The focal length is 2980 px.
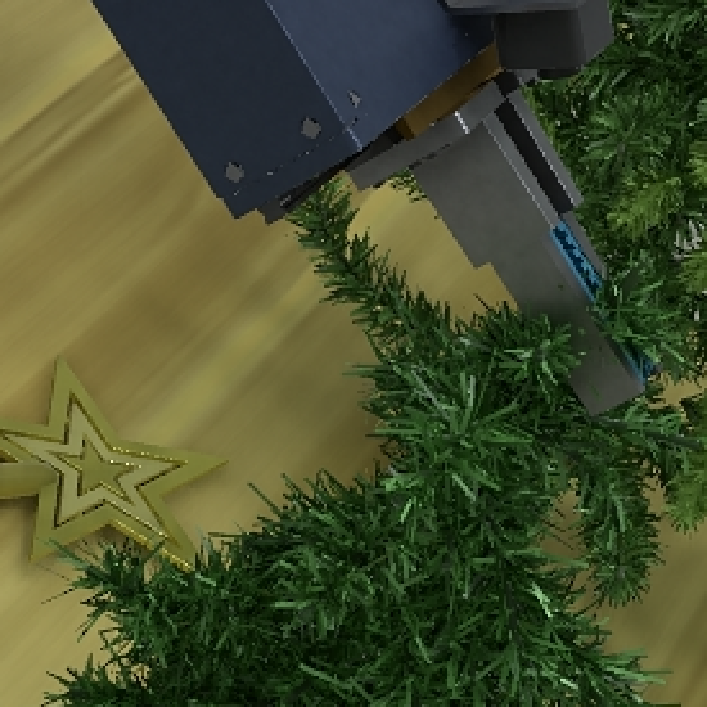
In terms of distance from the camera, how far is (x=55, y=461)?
1.286m

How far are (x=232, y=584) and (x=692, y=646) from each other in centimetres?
59.7

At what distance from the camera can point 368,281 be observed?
132.1cm

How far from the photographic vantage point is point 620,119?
1202 millimetres

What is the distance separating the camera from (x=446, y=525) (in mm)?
808

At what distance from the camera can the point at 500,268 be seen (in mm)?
779

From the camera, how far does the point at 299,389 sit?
141.7cm

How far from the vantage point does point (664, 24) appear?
1.248 meters

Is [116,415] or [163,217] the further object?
[163,217]

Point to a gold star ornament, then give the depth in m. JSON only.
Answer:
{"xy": [104, 456], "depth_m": 1.306}

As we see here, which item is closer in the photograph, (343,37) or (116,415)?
(343,37)

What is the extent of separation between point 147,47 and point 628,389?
16.0cm

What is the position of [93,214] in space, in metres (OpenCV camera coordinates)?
(-0.125, -0.067, 1.445)

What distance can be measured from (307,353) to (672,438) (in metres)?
0.640

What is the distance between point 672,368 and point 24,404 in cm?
29.3

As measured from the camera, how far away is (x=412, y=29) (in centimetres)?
73.8

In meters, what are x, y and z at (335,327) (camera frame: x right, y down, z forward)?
(-0.009, -0.013, 1.466)
